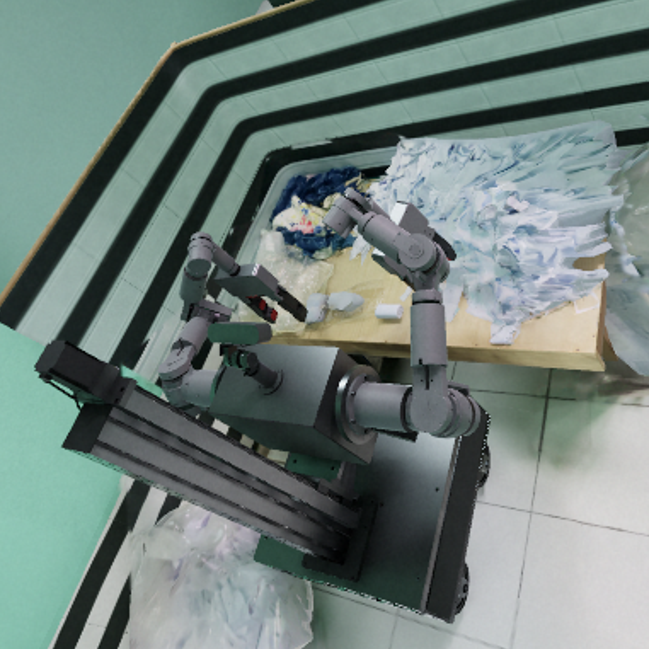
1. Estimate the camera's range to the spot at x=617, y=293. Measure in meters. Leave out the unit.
1.80
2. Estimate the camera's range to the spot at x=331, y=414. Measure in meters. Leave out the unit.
1.45
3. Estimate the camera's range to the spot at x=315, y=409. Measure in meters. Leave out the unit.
1.42
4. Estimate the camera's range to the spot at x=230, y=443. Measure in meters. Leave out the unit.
1.35
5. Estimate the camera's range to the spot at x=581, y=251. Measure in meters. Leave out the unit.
1.73
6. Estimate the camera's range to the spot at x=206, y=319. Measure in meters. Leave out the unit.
2.04
